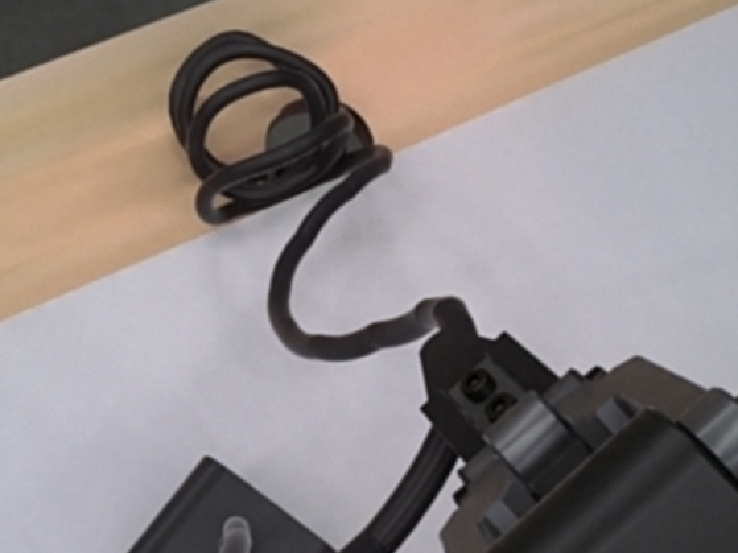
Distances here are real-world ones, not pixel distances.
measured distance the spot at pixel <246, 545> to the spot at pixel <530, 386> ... 13.8 centimetres
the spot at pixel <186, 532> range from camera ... 38.6 centimetres
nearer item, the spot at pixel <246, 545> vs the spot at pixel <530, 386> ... The spot at pixel <530, 386>
